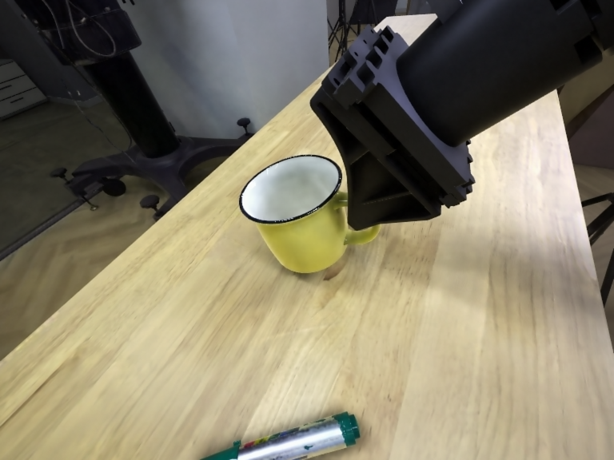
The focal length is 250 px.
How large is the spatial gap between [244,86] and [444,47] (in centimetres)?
150.9

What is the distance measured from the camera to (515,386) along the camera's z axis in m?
0.189

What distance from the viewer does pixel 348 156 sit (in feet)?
0.479

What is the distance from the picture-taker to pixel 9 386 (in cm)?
23.8

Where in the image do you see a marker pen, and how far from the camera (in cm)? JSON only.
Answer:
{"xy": [336, 430], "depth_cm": 17.1}

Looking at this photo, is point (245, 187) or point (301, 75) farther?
point (301, 75)

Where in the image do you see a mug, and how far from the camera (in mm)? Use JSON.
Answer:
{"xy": [298, 194], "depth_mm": 278}

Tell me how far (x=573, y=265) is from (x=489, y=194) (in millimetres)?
114

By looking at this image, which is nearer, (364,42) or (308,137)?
(364,42)

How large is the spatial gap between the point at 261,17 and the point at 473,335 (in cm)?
164.9

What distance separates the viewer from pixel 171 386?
220 millimetres

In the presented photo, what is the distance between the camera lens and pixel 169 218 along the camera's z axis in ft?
1.215

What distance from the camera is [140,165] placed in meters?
1.354

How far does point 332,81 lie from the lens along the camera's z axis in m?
0.114

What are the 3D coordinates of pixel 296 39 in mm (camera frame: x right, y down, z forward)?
(-69, -1223, 1574)

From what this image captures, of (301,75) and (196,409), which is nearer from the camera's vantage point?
(196,409)

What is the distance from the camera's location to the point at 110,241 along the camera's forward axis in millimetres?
1364

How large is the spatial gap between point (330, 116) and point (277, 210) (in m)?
0.157

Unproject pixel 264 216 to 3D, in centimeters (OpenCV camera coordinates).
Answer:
(-4.5, -1.4, 25.8)
